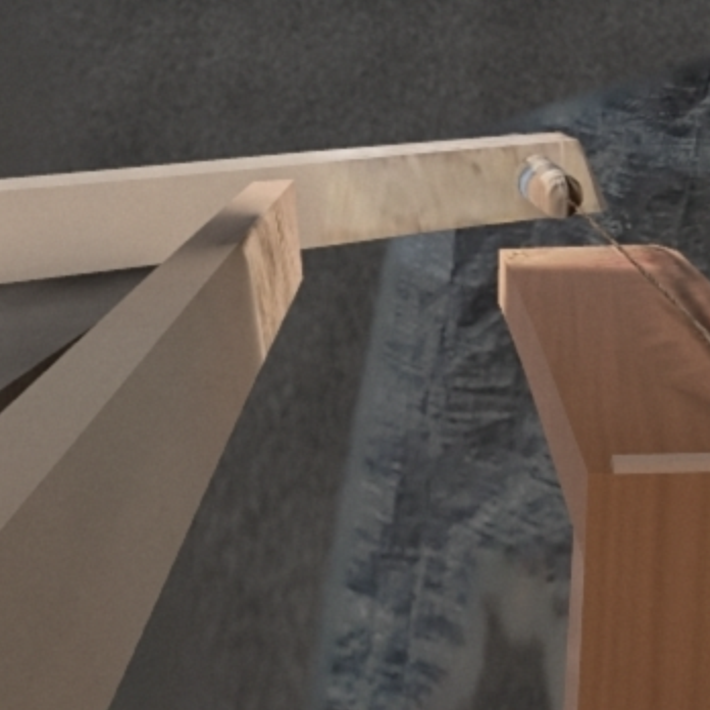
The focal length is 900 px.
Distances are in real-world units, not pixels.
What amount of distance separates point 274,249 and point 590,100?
0.446m

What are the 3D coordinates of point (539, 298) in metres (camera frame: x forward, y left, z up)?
(0.239, -0.050, 0.015)

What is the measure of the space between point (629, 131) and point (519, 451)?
0.992ft

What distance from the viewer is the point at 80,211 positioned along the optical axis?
338 mm

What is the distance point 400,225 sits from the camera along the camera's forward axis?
15.37 inches

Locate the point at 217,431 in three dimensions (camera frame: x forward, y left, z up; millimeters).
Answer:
(204, 30, -17)

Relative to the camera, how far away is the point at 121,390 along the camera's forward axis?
155 millimetres

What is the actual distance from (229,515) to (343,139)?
38.5cm

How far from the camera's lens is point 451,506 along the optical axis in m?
0.854

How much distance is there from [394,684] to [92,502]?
982mm

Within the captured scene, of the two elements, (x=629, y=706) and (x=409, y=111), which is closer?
(x=629, y=706)

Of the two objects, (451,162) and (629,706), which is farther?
(451,162)

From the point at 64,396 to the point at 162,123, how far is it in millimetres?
575

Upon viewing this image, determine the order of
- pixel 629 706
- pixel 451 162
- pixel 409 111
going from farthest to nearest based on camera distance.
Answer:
1. pixel 409 111
2. pixel 451 162
3. pixel 629 706

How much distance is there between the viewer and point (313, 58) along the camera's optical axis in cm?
66.2

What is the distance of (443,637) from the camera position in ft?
3.228

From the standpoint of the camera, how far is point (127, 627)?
5.63 inches

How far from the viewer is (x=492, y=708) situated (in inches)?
42.35

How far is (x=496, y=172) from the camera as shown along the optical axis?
39.8 centimetres

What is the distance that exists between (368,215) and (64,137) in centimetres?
40.0

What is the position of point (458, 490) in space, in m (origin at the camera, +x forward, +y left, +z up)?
(0.841, -0.098, -0.128)

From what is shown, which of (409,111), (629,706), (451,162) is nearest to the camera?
(629,706)
